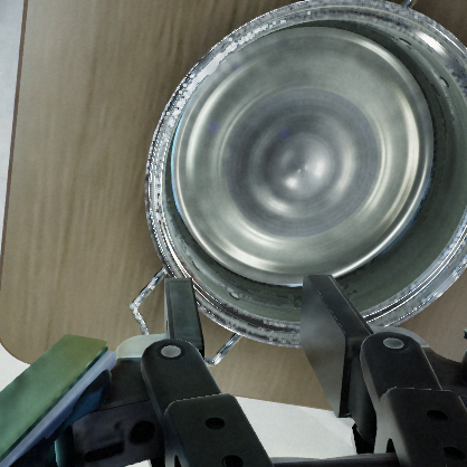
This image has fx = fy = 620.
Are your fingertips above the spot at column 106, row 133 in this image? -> No.
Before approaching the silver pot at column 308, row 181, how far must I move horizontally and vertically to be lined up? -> Needs 26 millimeters to the right and 24 millimeters up to point at the silver pot at column 308, row 181.
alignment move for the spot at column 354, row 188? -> Needs 41 millimeters to the right and 22 millimeters up to point at the spot at column 354, row 188.
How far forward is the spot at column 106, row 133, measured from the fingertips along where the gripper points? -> Approximately 43 millimeters.
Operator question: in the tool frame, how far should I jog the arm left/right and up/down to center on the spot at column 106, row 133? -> Aligning the claw with the spot at column 106, row 133 in the gripper frame takes 39 millimeters to the left and 39 millimeters up.
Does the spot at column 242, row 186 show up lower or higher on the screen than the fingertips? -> The spot at column 242, row 186 is higher in the shot.
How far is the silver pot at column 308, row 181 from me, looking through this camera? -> Depth: 200 millimeters.
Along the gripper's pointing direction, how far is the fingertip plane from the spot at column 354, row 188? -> About 40 millimeters, forward only.
